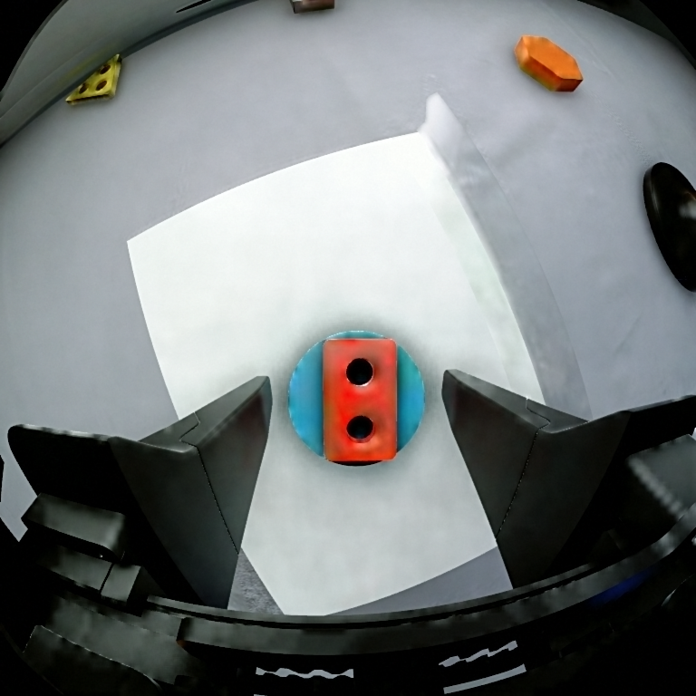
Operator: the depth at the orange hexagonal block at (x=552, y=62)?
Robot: 13.5 centimetres.
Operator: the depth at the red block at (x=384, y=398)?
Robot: 11.6 centimetres.
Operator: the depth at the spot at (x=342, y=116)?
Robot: 14.3 centimetres.
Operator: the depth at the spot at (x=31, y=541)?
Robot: 3.3 centimetres.
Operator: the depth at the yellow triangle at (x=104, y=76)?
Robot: 13.4 centimetres.
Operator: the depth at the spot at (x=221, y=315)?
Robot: 13.7 centimetres.
